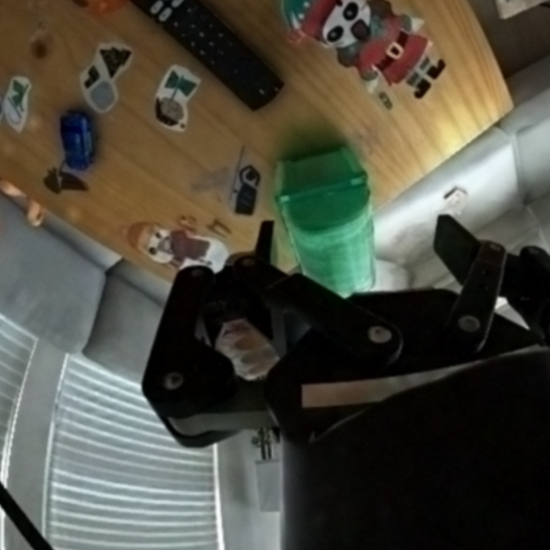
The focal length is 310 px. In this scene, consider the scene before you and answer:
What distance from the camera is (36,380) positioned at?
935 millimetres

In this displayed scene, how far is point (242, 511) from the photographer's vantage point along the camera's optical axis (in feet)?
4.63

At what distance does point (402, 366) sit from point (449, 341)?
15mm

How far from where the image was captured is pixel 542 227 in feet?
3.27

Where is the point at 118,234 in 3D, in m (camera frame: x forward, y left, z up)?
(0.361, 0.201, 0.045)

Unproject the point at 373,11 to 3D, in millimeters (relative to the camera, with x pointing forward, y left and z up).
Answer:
(177, -78, 214)

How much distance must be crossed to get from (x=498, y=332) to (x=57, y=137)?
381 millimetres

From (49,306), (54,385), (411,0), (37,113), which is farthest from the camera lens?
(54,385)

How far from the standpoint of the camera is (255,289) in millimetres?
102

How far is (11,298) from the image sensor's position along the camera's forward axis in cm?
81.0

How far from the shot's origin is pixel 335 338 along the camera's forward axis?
2.98 inches

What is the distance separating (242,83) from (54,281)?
1.11 meters

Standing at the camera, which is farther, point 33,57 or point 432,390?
point 33,57

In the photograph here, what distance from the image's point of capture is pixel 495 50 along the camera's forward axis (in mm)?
856

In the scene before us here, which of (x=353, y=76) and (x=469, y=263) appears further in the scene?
(x=353, y=76)

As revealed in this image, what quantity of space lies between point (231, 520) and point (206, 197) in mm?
1756

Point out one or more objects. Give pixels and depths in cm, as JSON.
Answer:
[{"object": "green container", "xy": [344, 250], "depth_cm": 25.7}, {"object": "black remote control", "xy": [218, 57], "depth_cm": 19.7}]

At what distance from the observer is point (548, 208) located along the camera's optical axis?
0.98 metres
